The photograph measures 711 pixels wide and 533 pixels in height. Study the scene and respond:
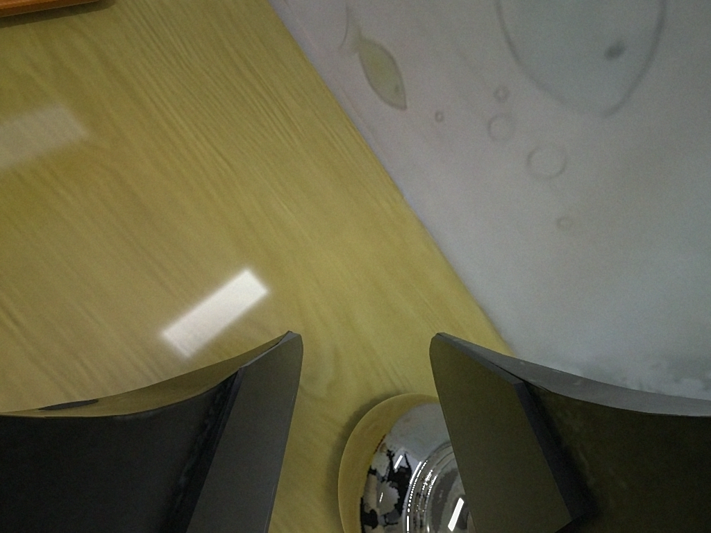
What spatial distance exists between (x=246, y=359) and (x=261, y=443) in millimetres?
20

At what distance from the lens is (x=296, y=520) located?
0.221 m

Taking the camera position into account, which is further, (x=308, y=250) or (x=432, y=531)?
(x=308, y=250)

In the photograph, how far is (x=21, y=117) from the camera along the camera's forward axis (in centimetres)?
20.4

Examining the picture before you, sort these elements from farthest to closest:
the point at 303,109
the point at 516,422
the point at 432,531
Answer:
the point at 303,109, the point at 432,531, the point at 516,422

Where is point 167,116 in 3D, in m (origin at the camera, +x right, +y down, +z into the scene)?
(-0.162, -0.129, 0.247)

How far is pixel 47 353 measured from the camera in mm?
183

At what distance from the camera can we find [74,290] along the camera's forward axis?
19.5cm

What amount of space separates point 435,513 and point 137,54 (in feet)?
1.375

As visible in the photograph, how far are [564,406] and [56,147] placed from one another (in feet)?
1.046

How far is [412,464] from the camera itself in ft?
0.613

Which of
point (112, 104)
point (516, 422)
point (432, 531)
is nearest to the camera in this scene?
point (516, 422)

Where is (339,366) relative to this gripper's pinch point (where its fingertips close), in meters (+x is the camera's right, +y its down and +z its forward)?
(-0.018, 0.067, 0.153)

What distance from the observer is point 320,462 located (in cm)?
23.7

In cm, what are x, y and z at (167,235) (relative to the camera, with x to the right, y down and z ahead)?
(-14.9, -2.4, 22.7)

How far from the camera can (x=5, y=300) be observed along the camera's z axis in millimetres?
180

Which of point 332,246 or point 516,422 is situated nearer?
point 516,422

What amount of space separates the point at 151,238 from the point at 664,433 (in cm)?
27.3

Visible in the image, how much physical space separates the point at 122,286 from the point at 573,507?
0.856 feet

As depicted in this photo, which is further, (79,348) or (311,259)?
(311,259)

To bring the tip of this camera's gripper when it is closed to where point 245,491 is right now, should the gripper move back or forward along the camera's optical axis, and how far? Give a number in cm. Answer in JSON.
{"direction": "back", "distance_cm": 5.0}

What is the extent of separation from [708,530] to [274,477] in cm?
8.4

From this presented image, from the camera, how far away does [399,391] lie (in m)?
0.283

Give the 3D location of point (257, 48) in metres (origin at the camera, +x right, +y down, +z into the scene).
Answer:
(-0.104, -0.231, 0.302)

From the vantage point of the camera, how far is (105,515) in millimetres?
30

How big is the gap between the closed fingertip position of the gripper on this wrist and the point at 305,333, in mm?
158

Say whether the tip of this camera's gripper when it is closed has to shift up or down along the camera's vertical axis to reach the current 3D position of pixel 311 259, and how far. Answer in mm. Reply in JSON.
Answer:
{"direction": "up", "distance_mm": 31}
